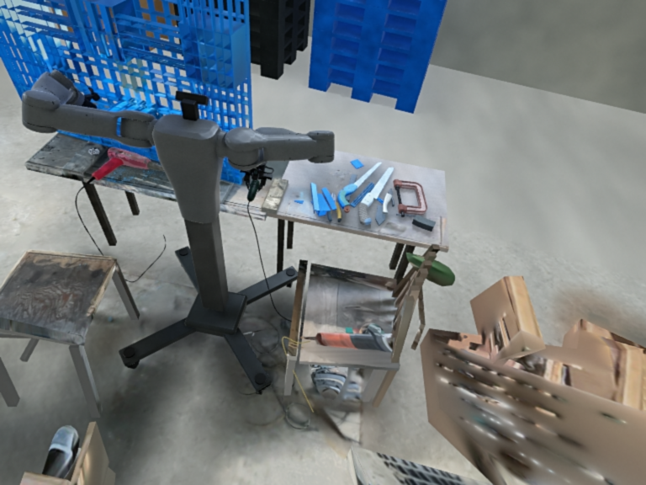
**Question:** Let me know the depth of the blue handled hand saw at (346, 189).
[A] 1.9 m
[B] 1.1 m
**Answer:** A

**Question:** Which of the wooden stool at (55, 295) or pixel (184, 165) is the shorter distance from the camera?
[A] the wooden stool at (55, 295)
[B] pixel (184, 165)
**Answer:** B

**Question:** Which is farther out, the red heat gun at (134, 158) or pixel (208, 53)?
[A] the red heat gun at (134, 158)
[B] pixel (208, 53)
**Answer:** A

**Question:** What distance is the pruning saw at (367, 219) from the camera at?
[A] 1.0 m
[B] 1.9 m
**Answer:** B

**Question:** Along the viewing direction, how far away is pixel (20, 288)?
[A] 1.0 m
[B] 6.1 m
[C] 1.8 m
[D] 3.3 m
**Answer:** C

**Question:** Between the red heat gun at (134, 158) and the wooden stool at (55, 295), what's the distance?
[A] 0.3 m
[B] 0.7 m
**Answer:** B

**Question:** Checking: how far is the pruning saw at (367, 219) from the blue handled hand saw at (346, 189)? No need to be exact.
**Answer:** 0.2 m

**Question:** Calculate the distance from pixel (71, 280) to pixel (82, 18).
[A] 0.3 m
[B] 0.2 m
[C] 1.1 m
[D] 0.6 m
**Answer:** C

